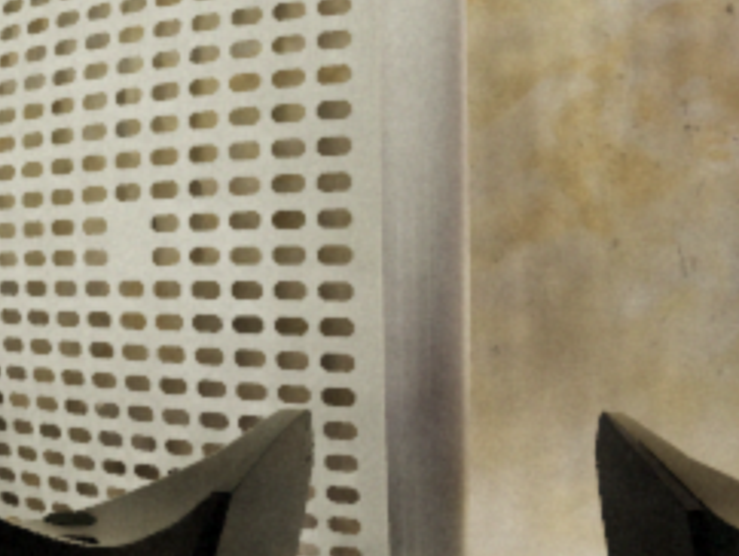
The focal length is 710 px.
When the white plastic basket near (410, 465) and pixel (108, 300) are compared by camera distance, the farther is pixel (108, 300).
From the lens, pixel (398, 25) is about 113 millimetres away.
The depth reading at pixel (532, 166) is 213 millimetres.
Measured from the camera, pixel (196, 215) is 245 millimetres away.
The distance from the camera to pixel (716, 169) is 197 millimetres.
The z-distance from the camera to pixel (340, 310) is 228 millimetres.
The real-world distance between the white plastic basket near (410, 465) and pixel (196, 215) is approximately 153 millimetres.
